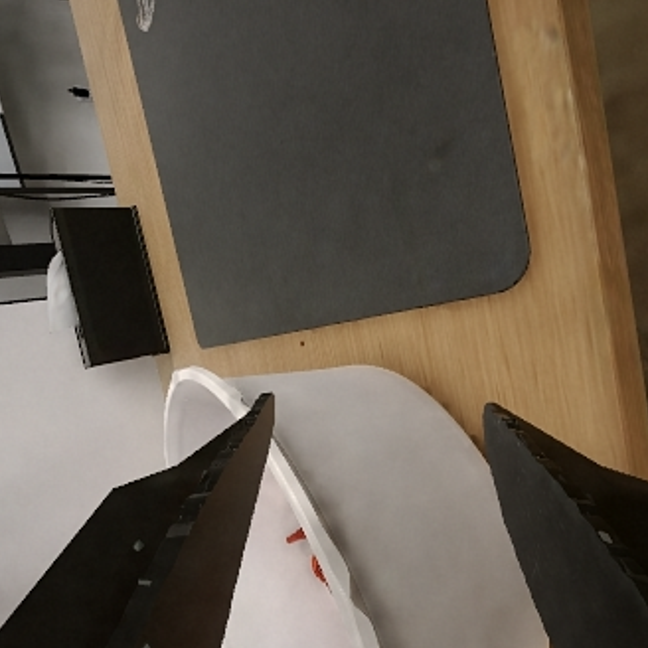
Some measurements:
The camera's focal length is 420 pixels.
[INFO] the dark gray table mat at (315, 107) distance along gripper axis: 18 centimeters.
[INFO] the point at (490, 149) distance from fingertips: 11 centimeters.
[INFO] the point at (485, 516) separation from fingertips: 10 centimeters.
[INFO] finger alignment to the dark gray table mat at (315, 107): Left 3 centimeters, then up 8 centimeters.
